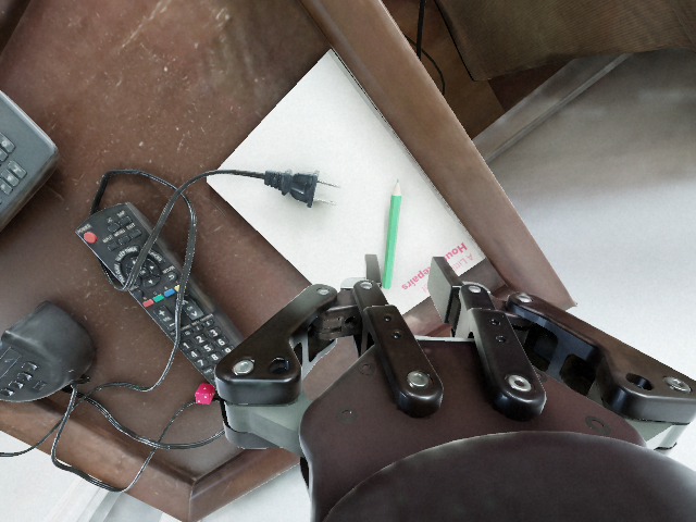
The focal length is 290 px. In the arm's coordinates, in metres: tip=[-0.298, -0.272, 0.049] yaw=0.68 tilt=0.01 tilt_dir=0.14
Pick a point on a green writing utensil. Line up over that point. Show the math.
Green writing utensil: pixel (387, 285)
Going straight down, the gripper lands at: (389, 238)
Offset right in the image ≈ 0.002 m
Offset up in the image ≈ -0.040 m
Image right, in the arm's axes = (cos(yaw), sin(yaw)) = (cos(0.68), sin(0.68)) = (0.778, 0.629)
Image up, in the arm's axes = (-sin(yaw), cos(yaw)) = (-0.629, 0.778)
Move = offset right × image right + offset up × image up = 0.002 × (0.778, 0.629) + (-0.040) × (-0.629, 0.778) = (0.027, -0.030) m
Goal = tip + move = (-0.298, -0.272) + (0.027, -0.030) = (-0.271, -0.302) m
Distance to move = √(0.027² + (-0.030)²) = 0.040 m
Already lined up (within 0.02 m)? 0.040 ≥ 0.02, so no
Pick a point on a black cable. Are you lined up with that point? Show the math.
Black cable: pixel (308, 181)
Going straight down, the gripper lands at: (389, 238)
Offset right in the image ≈ -0.060 m
Offset up in the image ≈ 0.042 m
Image right, in the arm's axes = (cos(yaw), sin(yaw)) = (cos(0.68), sin(0.68)) = (0.778, 0.629)
Image up, in the arm's axes = (-sin(yaw), cos(yaw)) = (-0.629, 0.778)
Move = offset right × image right + offset up × image up = -0.060 × (0.778, 0.629) + 0.042 × (-0.629, 0.778) = (-0.073, -0.005) m
Goal = tip + move = (-0.298, -0.272) + (-0.073, -0.005) = (-0.371, -0.277) m
Distance to move = √((-0.073)² + (-0.005)²) = 0.073 m
Lined up (within 0.02 m)? 0.073 ≥ 0.02, so no
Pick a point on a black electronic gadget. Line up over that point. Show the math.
Black electronic gadget: pixel (36, 365)
Going straight down, the gripper lands at: (389, 238)
Offset right in the image ≈ -0.288 m
Offset up in the image ≈ -0.117 m
Image right, in the arm's axes = (cos(yaw), sin(yaw)) = (cos(0.68), sin(0.68)) = (0.778, 0.629)
Image up, in the arm's axes = (-sin(yaw), cos(yaw)) = (-0.629, 0.778)
Move = offset right × image right + offset up × image up = -0.288 × (0.778, 0.629) + (-0.117) × (-0.629, 0.778) = (-0.150, -0.272) m
Goal = tip + move = (-0.298, -0.272) + (-0.150, -0.272) = (-0.448, -0.544) m
Distance to move = √((-0.150)² + (-0.272)²) = 0.311 m
Already lined up (within 0.02 m)? 0.311 ≥ 0.02, so no
